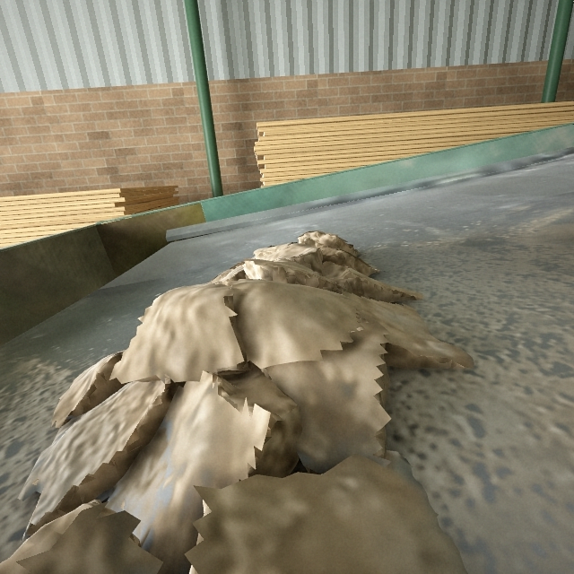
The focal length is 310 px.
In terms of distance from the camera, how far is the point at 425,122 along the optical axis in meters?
1.845

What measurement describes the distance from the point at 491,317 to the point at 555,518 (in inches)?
4.24

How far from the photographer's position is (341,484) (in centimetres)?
8.3

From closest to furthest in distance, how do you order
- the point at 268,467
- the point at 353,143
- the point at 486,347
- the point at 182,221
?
the point at 268,467 < the point at 486,347 < the point at 182,221 < the point at 353,143

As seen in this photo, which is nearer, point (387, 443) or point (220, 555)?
point (220, 555)

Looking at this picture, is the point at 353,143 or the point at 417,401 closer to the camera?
the point at 417,401

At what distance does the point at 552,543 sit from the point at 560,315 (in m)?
0.121

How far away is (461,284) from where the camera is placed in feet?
0.683

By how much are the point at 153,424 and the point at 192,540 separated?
1.77 inches

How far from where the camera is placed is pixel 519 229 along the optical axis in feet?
1.038

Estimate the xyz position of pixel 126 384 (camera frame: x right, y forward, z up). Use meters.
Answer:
(-0.082, 0.156, -0.049)

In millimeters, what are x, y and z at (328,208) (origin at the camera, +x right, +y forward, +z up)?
(100, 739, 188)

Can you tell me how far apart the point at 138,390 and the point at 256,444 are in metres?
0.068

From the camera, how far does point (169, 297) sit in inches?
5.17

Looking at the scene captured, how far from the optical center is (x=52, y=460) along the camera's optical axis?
11.7cm

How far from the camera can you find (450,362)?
5.17 inches

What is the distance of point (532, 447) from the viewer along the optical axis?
9.0 cm
